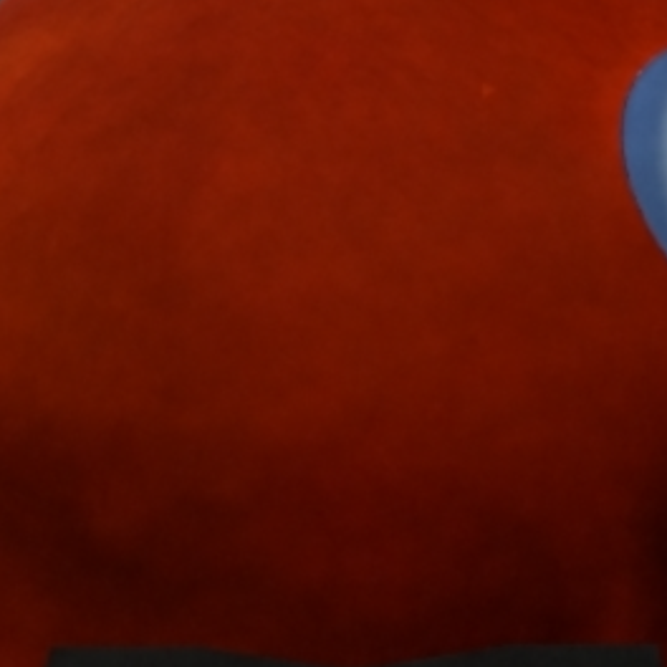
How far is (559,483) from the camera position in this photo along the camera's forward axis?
112 millimetres

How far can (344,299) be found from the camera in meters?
0.11

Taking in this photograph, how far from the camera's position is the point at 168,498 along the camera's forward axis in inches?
4.40

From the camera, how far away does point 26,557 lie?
12.0 cm

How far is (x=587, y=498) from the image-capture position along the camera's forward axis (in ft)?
0.37

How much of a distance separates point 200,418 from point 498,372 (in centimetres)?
1.8

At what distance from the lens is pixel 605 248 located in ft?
0.37

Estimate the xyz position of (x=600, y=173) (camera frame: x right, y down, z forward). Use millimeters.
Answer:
(17, -10, 115)

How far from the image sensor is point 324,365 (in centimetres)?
10.9

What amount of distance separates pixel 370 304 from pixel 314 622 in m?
0.02

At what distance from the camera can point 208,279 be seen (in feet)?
0.36

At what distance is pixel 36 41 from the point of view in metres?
0.12

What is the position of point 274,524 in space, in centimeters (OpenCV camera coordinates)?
(-0.4, 1.1, 11.1)

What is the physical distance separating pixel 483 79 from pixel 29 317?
33 millimetres

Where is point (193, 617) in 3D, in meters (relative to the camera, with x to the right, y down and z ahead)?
(-0.009, 0.017, 0.114)
